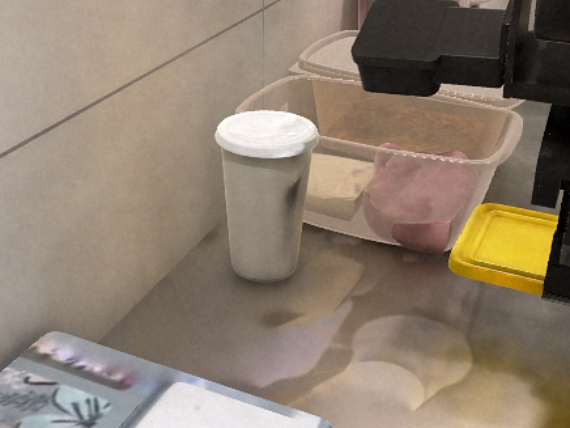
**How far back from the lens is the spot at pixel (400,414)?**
55 cm

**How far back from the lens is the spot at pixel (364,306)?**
66 cm

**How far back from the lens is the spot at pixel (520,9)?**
36 cm

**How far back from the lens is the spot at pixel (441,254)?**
74 cm

